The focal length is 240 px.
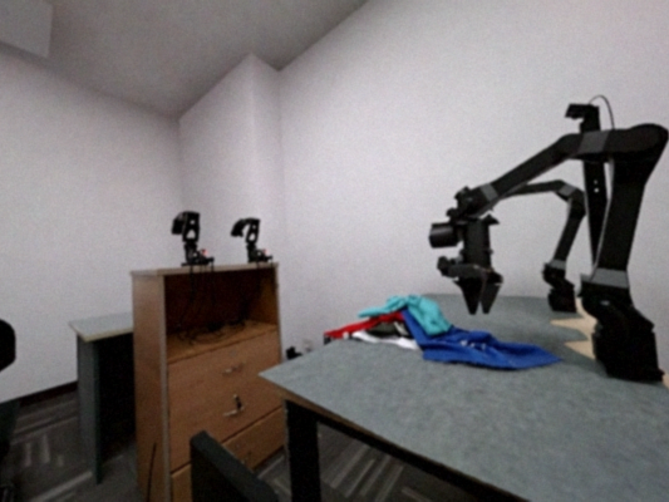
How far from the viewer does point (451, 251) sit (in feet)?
4.482

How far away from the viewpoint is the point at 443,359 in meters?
0.497

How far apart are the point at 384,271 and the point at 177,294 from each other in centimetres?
121.8

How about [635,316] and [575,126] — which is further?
[575,126]

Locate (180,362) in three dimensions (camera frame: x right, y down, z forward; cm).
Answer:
(-59.6, 43.1, 95.8)

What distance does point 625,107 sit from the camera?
3.125 ft

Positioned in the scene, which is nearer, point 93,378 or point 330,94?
point 93,378

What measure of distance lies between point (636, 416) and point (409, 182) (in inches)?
53.77

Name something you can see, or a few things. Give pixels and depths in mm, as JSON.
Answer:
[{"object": "red shirt", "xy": [385, 318], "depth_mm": 655}, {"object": "turquoise shirt", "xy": [414, 304], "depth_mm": 625}, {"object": "blue shirt", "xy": [451, 348], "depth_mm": 507}, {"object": "wooden furniture", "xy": [225, 367], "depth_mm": 1088}, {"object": "white shirt", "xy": [412, 343], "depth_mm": 606}]

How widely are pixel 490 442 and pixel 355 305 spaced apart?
4.909ft

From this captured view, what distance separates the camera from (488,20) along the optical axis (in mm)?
1242

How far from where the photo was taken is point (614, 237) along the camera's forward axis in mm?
402

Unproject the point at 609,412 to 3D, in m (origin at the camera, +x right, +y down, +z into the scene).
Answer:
(0.369, 0.216, 0.321)

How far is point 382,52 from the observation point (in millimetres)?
1624

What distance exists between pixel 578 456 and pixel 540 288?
1.116 m

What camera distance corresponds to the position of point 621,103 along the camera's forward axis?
0.959 meters

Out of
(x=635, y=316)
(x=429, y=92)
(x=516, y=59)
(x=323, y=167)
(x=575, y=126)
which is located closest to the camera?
(x=635, y=316)

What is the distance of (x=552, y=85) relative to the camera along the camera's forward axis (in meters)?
1.089
